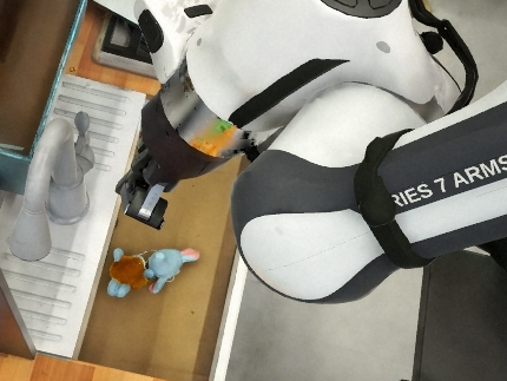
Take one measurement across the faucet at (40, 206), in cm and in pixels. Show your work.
Real size ≈ 13.1 cm
Edge pixels: (23, 260), (69, 122)
Size in pixels = √((69 − 23)² + (260 − 122)²) = 145 px
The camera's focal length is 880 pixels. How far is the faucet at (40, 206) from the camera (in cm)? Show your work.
Depth = focal length × real size / size in pixels = 880 × 13.1 / 145 = 79.5 cm
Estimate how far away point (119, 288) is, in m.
1.005
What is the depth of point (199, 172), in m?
0.656
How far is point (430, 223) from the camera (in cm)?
42.8
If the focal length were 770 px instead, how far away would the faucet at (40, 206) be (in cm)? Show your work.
Depth = focal length × real size / size in pixels = 770 × 13.1 / 145 = 69.6 cm
